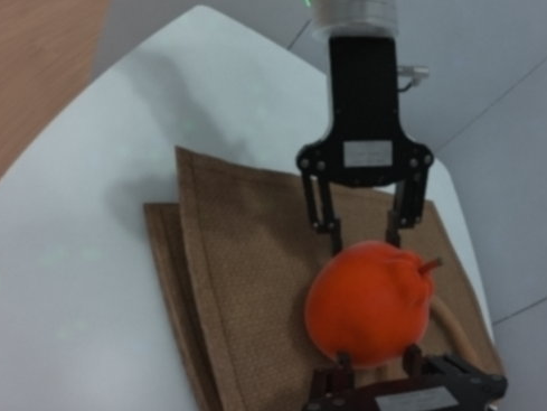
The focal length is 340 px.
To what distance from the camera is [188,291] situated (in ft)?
0.69

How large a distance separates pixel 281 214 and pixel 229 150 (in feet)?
0.33

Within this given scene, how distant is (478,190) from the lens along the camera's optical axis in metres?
0.57

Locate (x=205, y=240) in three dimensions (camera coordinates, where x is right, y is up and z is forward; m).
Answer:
(-0.043, -0.021, 0.209)

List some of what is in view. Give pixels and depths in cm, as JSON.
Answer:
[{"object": "orange", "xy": [379, 299], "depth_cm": 16.7}]

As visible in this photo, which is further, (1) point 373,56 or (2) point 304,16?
(2) point 304,16

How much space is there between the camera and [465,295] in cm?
35.1

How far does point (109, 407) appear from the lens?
14.9cm

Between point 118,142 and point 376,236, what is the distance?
25.1 cm

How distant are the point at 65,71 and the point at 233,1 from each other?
3.734 ft

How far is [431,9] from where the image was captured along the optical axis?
0.48 meters

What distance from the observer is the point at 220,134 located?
0.33 metres

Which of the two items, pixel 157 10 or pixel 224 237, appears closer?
pixel 224 237

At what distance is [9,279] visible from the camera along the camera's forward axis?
15.7cm

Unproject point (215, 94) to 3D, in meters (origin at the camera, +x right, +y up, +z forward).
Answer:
(-0.066, 0.126, 0.368)

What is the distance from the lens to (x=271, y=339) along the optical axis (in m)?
0.19

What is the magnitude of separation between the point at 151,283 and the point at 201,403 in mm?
83
